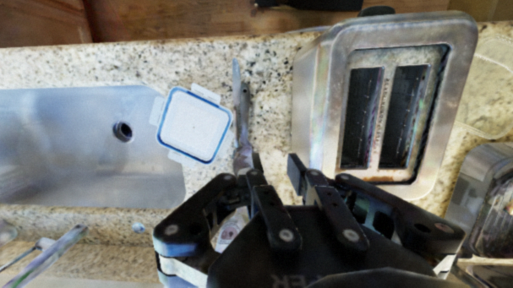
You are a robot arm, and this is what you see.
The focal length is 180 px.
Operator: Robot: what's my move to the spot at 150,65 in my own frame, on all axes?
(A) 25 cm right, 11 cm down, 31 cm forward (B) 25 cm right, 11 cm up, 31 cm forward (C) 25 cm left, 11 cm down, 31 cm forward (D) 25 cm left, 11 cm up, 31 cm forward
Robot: D
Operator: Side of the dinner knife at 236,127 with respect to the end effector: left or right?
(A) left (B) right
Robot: A
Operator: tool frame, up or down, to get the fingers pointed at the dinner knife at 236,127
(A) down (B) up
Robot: A
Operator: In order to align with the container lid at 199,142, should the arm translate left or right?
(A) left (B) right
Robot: A
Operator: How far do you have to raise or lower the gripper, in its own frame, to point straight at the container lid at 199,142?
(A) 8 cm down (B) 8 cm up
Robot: A
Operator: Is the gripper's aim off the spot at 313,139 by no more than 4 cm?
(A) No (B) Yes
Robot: A
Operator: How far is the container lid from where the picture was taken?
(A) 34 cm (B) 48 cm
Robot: B
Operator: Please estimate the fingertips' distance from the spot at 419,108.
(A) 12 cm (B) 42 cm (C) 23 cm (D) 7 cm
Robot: C
